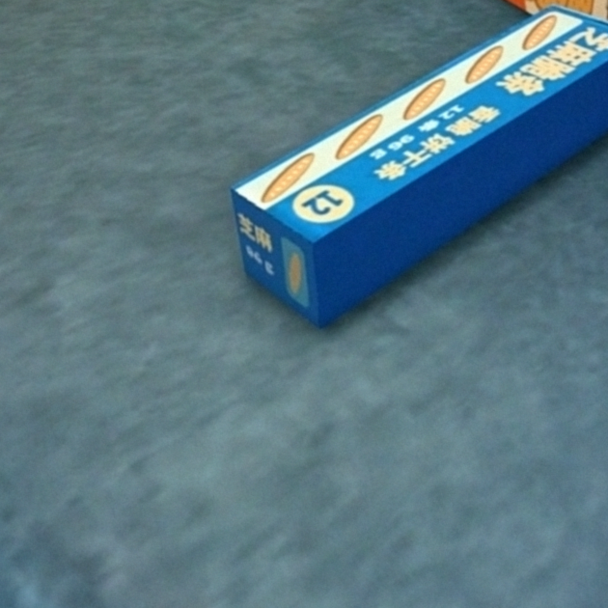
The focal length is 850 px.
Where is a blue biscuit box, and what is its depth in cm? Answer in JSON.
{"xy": [315, 249], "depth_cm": 31.1}
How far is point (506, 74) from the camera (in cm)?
38.2
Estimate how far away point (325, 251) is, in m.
0.316
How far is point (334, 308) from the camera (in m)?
0.337
